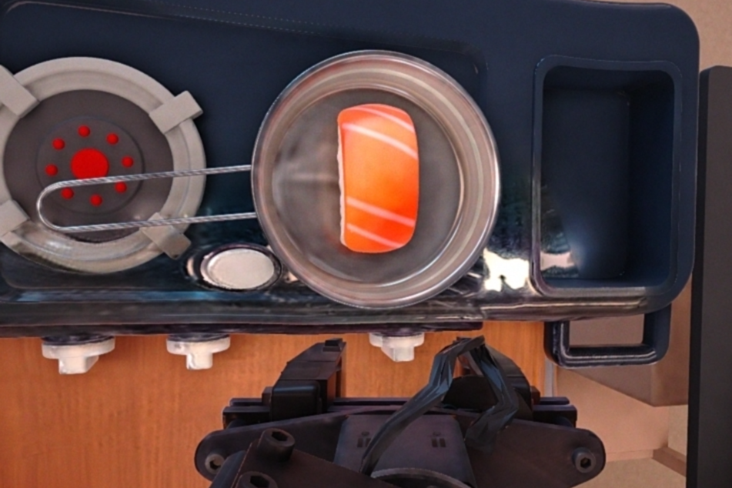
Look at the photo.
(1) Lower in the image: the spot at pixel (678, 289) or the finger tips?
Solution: The finger tips.
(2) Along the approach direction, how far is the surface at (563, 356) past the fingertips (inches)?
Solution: 2.7 inches.
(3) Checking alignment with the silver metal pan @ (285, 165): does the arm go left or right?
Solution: Left.
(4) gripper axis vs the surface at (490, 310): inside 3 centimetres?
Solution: No.
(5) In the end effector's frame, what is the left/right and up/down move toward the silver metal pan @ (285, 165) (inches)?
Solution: 1.8 inches left, 3.0 inches up.
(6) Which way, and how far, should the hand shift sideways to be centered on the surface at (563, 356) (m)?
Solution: 0.081 metres right.
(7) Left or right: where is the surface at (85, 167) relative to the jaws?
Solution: Left.
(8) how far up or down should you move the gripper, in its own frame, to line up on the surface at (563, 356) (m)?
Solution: 0.014 metres down.
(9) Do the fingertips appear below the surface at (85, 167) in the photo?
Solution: Yes.
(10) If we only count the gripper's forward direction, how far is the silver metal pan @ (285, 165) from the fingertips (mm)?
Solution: 29 millimetres.
